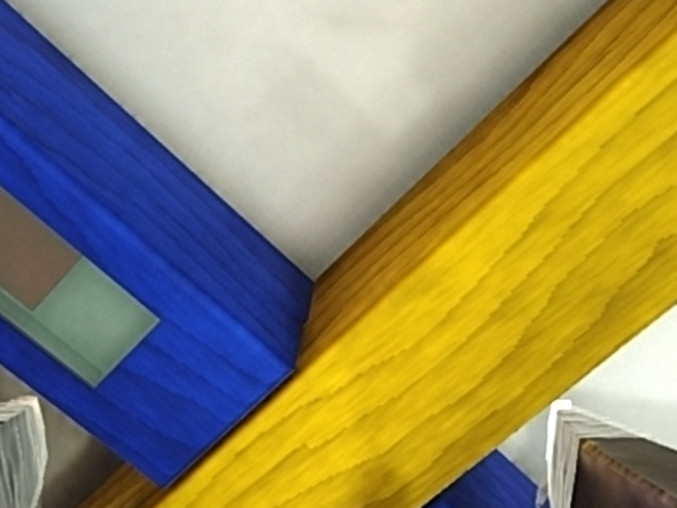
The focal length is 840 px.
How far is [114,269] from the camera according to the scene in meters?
0.10

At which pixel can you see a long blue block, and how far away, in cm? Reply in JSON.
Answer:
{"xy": [150, 287], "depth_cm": 10.2}

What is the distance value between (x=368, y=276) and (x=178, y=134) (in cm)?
4.1

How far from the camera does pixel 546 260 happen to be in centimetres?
9.9

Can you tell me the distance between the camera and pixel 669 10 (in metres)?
0.10

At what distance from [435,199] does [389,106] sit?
0.071ft

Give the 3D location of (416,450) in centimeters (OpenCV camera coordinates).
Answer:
(1.0, 2.6, 10.8)

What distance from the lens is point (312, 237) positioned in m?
0.14

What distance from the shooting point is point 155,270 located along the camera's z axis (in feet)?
0.33

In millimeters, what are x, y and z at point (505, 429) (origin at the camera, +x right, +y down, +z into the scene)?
(22, 23, 107)

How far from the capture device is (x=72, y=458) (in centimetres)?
15.3

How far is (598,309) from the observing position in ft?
0.33

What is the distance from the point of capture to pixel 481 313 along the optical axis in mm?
101
